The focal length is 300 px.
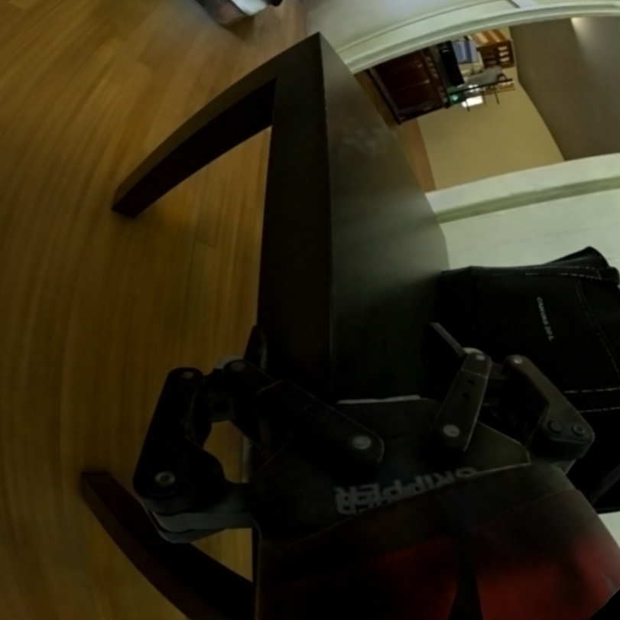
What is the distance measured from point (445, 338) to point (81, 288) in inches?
19.75

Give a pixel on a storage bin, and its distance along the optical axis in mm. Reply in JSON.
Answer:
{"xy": [222, 1], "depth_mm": 595}

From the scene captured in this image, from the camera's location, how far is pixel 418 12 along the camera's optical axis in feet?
2.91

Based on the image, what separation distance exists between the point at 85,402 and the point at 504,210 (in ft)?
3.20

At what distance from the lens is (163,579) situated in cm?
18.2

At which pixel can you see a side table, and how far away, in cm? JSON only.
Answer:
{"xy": [337, 340], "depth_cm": 14.6}

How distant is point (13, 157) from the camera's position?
0.27 m

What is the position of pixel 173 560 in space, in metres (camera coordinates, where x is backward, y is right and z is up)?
(-0.198, -0.124, -0.242)

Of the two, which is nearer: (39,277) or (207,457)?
(207,457)

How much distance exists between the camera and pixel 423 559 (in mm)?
28

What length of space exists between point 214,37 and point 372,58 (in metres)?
0.71

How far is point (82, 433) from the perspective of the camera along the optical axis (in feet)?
1.17

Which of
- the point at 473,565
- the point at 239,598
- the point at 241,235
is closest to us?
the point at 473,565

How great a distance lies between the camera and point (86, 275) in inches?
15.69

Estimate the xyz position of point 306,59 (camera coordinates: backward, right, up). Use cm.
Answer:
(-20.3, 0.0, 22.0)

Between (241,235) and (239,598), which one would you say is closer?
(239,598)

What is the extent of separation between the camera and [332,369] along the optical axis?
5.50 inches

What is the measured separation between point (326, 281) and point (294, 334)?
31mm

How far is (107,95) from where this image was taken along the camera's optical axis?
406mm
